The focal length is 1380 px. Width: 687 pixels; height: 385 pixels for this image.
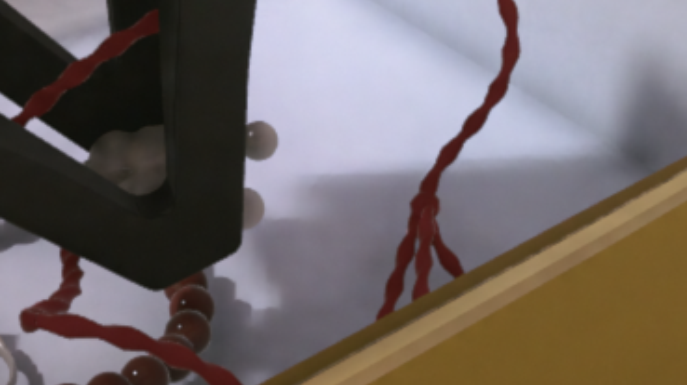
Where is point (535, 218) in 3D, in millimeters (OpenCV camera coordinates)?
(37, 5, 266)

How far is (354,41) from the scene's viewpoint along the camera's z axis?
1.034ft

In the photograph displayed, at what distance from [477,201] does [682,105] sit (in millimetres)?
46

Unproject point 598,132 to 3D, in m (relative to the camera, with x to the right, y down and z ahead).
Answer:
(0.055, -0.013, 0.292)

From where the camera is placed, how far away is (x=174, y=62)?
0.552 ft

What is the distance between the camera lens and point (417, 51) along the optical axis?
1.032 ft

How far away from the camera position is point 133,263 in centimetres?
19.0

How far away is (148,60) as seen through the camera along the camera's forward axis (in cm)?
21.4

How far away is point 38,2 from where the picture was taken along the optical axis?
1.035 feet

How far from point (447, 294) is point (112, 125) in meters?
0.15

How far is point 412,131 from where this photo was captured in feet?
0.94

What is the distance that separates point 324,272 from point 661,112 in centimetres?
8.0

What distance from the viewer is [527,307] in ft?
0.27

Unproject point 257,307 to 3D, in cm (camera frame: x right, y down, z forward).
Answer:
(-1.5, 2.0, 23.7)

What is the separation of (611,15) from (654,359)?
7.30 inches

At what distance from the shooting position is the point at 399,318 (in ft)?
0.25
